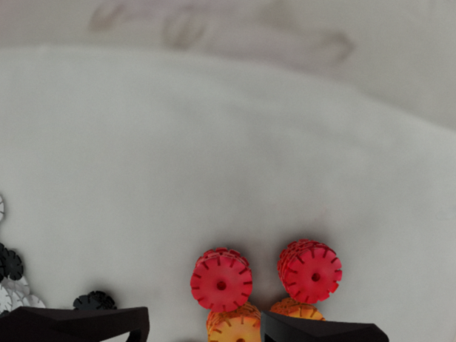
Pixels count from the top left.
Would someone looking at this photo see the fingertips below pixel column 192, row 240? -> Yes.
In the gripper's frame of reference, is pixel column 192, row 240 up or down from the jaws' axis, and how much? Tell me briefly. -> It's 2.9 cm up in the gripper's frame.
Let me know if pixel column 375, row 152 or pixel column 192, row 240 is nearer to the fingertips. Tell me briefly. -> Pretty sure it's pixel column 192, row 240.
